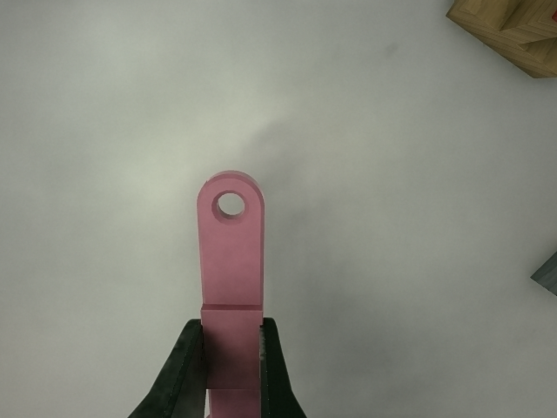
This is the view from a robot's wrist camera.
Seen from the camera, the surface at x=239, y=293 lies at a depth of 9.3 cm.
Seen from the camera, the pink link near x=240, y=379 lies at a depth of 10.0 cm.
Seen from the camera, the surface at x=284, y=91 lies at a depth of 12.1 cm.
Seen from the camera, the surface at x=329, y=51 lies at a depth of 11.8 cm.
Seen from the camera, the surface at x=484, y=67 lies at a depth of 12.2 cm.
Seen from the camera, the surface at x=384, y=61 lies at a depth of 12.0 cm.
